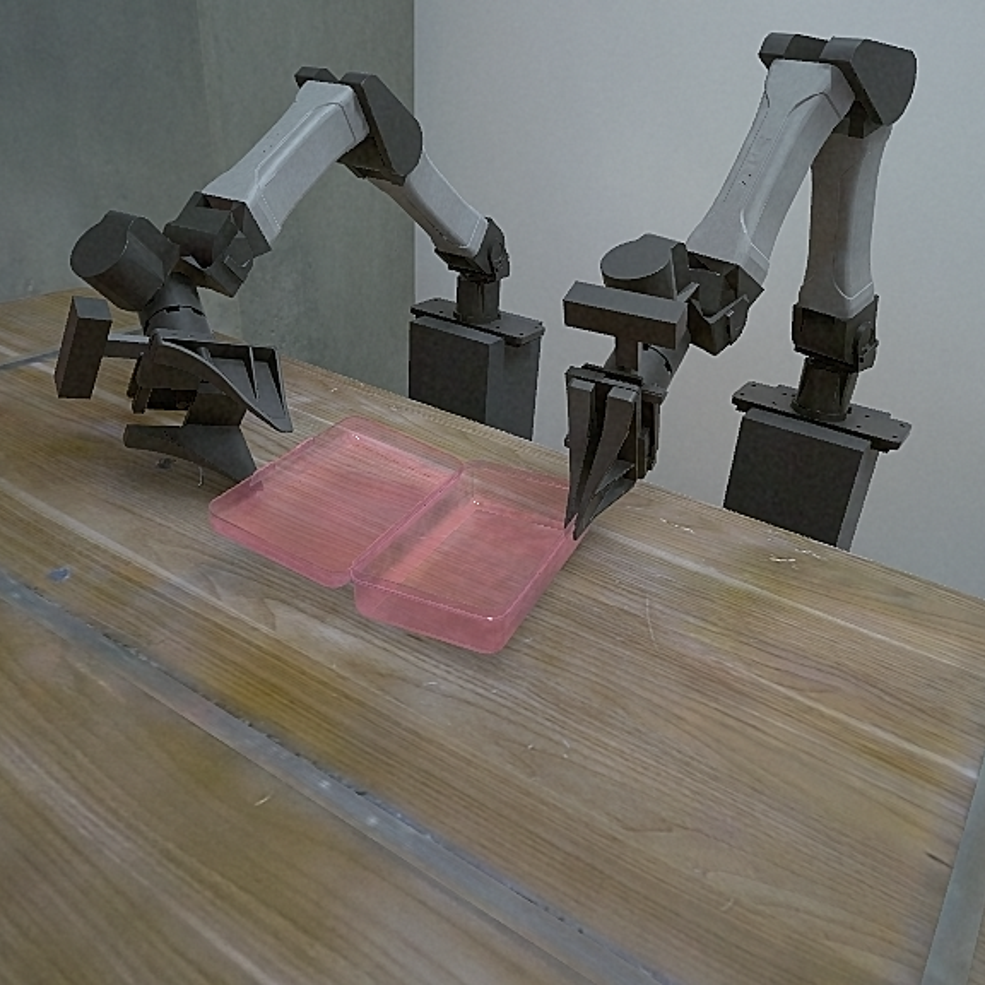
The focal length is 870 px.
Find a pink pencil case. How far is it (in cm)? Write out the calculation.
Pixel: (474, 536)
Edge pixels: (244, 480), (555, 575)
Size in the image = sqrt((555 - 244)^2 + (575 - 480)^2) = 325 px
Actual size ≈ 26.1 cm
Distance from the camera = focal length * actual size / size in the image = 870 * 26.1 / 325 = 69.9 cm
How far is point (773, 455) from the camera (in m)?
1.014
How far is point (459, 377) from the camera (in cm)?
123.4
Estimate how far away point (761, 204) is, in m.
0.742
